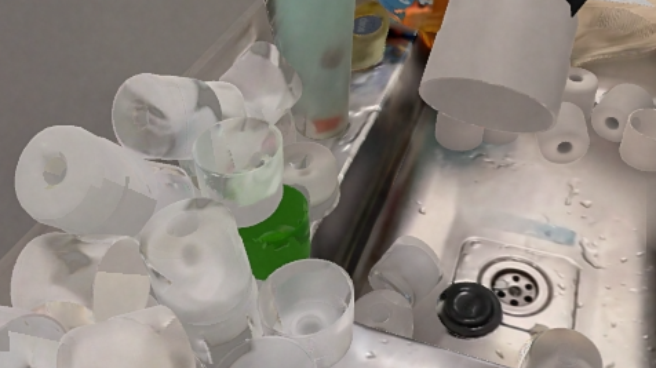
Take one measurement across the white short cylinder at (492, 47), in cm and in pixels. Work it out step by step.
Physical span ≈ 5.7 cm
Opposite edges: (437, 34), (570, 67)
Span in the image = sqrt((570 - 437)^2 + (67 - 34)^2) = 137 px
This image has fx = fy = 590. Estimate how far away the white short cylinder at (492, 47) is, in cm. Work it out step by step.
Depth = focal length * physical span / span in the image = 590 * 5.7 / 137 = 24.5 cm
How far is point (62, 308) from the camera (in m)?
0.322
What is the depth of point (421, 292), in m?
0.542
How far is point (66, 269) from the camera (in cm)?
32.3
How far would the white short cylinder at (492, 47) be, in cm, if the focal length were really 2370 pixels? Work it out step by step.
Depth = focal length * physical span / span in the image = 2370 * 5.7 / 137 = 98.6 cm
